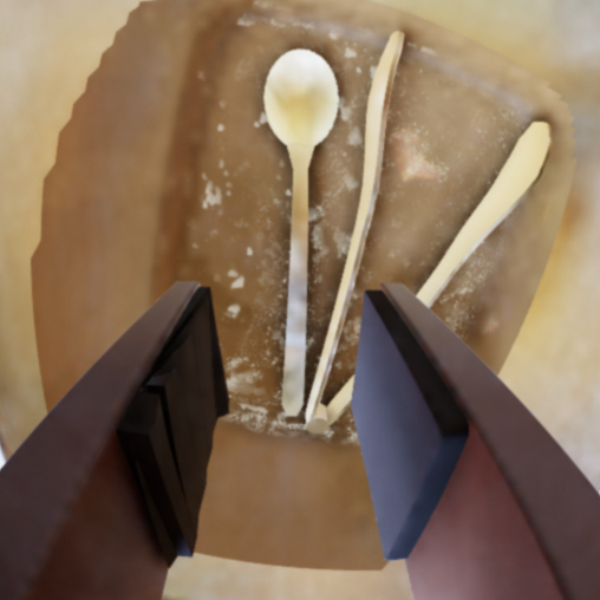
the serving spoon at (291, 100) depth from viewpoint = 17.5 cm
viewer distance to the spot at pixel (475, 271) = 21.9 cm
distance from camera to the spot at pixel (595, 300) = 13.6 cm
